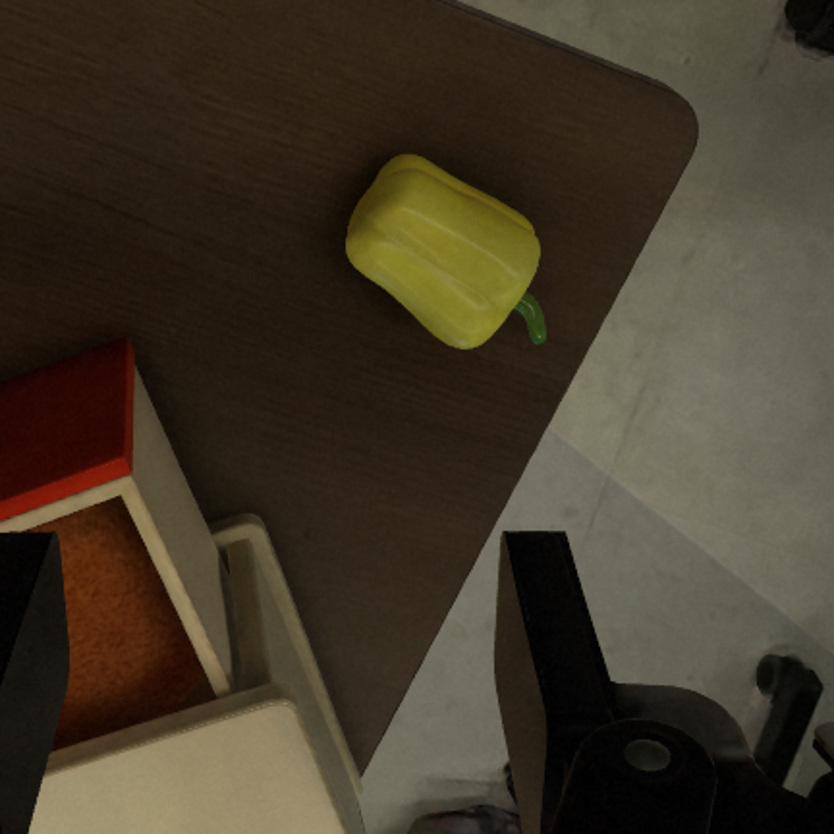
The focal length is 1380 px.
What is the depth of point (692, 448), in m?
1.41
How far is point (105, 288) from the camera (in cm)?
46.0
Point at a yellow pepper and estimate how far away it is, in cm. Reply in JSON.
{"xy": [464, 275], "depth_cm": 43.0}
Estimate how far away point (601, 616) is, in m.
1.50
